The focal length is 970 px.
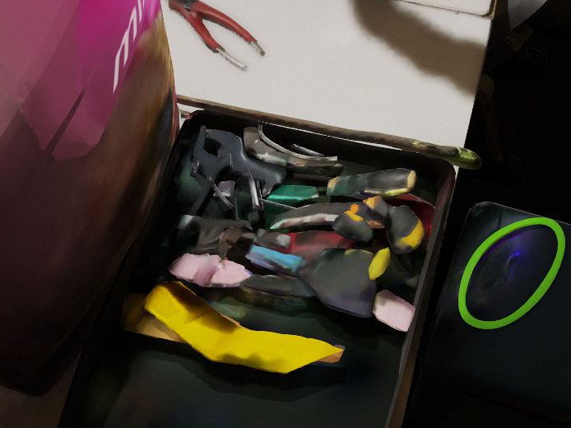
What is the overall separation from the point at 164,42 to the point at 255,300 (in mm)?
352

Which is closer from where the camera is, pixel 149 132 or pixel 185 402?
pixel 149 132

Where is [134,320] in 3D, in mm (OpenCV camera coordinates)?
(-189, 134, 1224)

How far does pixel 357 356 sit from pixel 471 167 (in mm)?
300

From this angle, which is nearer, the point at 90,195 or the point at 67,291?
the point at 90,195

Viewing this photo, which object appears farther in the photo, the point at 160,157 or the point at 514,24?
the point at 514,24

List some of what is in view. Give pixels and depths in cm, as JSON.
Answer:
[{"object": "grey spring clamp", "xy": [234, 154], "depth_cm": 130.6}, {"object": "black speaker", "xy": [530, 327], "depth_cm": 123.7}, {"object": "long thin rod", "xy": [425, 149], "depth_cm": 124.7}]

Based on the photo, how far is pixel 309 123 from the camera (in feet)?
4.19

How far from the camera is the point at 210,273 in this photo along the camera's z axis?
1.25 metres

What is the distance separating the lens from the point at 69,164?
0.96 metres

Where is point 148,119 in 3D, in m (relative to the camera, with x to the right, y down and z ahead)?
(-0.155, -0.106, 1.100)

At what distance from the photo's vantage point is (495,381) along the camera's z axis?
1220 mm

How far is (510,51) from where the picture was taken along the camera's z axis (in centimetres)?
162.3

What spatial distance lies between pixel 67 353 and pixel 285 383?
0.28 m

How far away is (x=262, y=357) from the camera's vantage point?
3.885 ft

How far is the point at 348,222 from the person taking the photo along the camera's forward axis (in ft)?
4.00

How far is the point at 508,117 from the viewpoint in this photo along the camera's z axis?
2.18 metres

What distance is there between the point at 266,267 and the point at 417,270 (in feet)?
0.65
